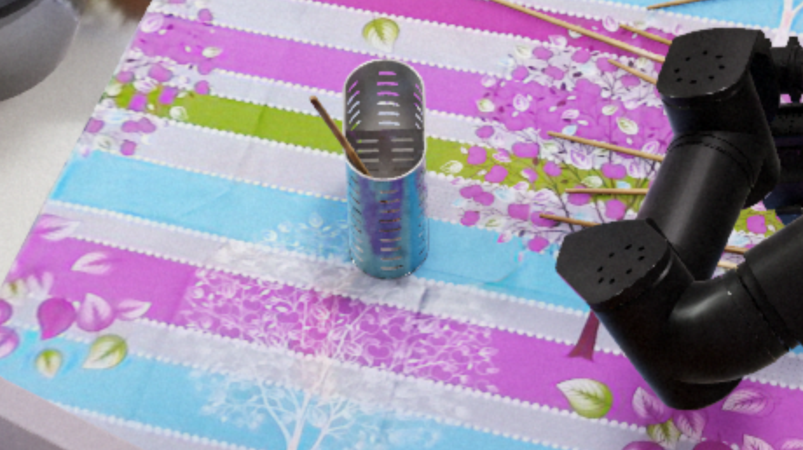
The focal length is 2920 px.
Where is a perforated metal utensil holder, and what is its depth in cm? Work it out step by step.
Position in the image: (391, 171)
Opposite edges: (382, 59), (388, 280)
Apparent span = √((388 − 382)² + (280 − 59)²) = 221 px
Actual span ≈ 20.4 cm
Distance from the camera = focal length × actual span / apparent span = 2920 × 20.4 / 221 = 269.5 cm
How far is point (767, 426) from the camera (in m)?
2.540
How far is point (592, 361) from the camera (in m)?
2.603
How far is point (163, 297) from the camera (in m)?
2.689
